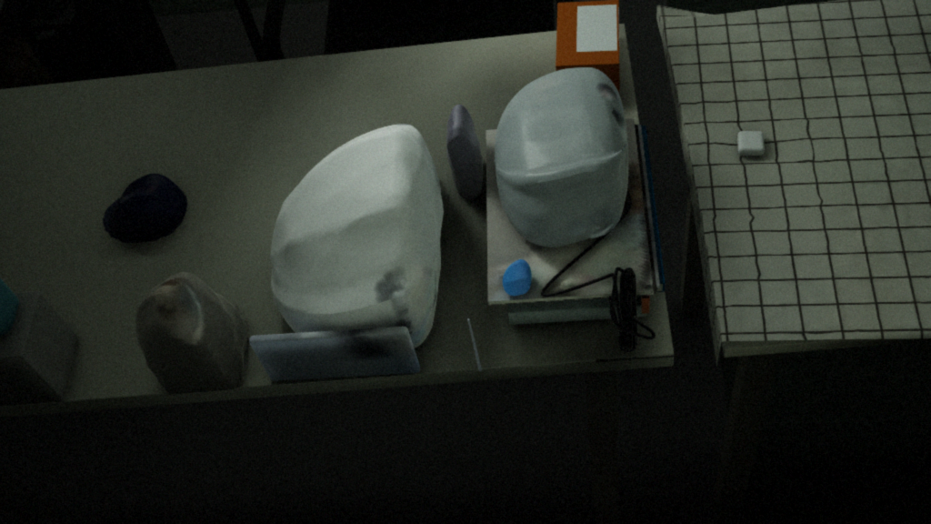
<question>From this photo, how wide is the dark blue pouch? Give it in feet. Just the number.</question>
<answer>0.4</answer>
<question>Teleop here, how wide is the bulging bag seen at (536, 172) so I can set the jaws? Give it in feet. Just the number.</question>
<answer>0.6</answer>
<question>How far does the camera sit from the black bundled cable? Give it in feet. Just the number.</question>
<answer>4.4</answer>
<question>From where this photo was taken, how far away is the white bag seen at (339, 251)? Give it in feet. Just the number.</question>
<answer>4.3</answer>
